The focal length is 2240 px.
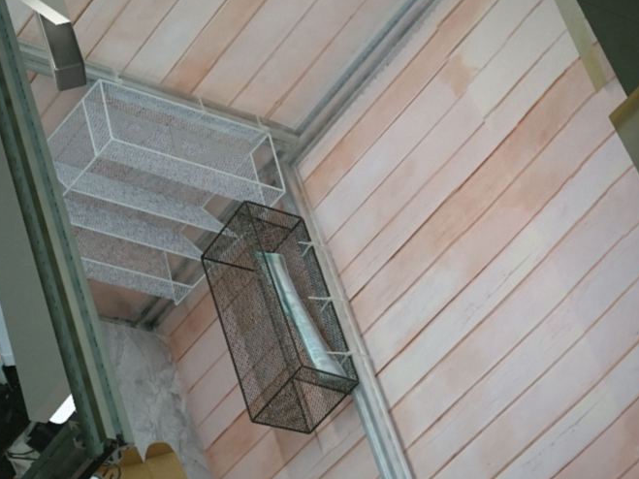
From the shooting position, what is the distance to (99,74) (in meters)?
3.278

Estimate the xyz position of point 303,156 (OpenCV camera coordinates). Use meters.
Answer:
(-0.024, -0.130, 3.526)

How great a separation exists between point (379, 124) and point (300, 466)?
0.534 m

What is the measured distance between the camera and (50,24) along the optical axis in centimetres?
235.0

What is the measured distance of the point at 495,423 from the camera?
3090mm

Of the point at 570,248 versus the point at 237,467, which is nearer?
the point at 570,248

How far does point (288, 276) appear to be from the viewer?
334.9 cm

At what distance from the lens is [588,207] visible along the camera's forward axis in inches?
119.84

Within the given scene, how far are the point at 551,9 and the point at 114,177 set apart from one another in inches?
28.97

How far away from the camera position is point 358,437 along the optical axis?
3302mm

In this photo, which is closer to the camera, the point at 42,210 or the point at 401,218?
the point at 42,210

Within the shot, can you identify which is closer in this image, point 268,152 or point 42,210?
point 42,210

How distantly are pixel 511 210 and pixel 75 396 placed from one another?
4.377ft

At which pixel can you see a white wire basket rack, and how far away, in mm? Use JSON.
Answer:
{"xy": [190, 211], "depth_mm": 3483}

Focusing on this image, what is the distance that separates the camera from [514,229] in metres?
3.152

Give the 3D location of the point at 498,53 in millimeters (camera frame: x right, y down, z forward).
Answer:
(260, -269, 3242)

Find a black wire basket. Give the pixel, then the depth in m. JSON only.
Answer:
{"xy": [297, 354], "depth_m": 3.193}

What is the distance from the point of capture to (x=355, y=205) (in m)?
3.417

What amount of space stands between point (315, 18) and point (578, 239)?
58.0 cm
